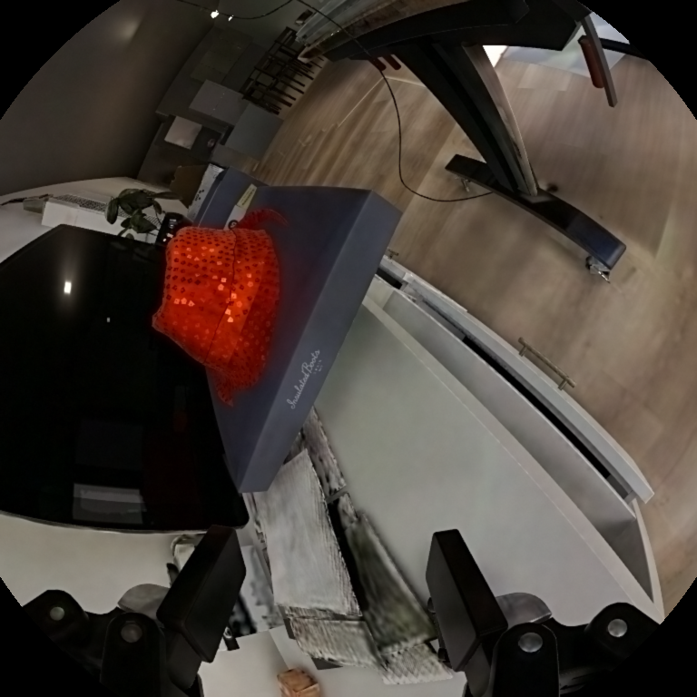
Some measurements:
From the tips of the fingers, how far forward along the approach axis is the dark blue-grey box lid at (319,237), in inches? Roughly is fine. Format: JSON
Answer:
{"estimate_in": 5}
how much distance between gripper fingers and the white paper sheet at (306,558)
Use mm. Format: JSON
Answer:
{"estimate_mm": 195}
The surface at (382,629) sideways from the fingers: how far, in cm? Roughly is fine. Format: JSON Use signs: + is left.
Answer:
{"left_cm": -3}
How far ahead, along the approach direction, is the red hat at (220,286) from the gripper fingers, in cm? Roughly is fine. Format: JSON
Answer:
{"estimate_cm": 15}
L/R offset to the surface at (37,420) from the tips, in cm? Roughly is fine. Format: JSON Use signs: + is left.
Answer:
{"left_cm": 36}
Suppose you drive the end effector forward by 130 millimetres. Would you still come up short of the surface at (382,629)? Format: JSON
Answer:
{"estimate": false}
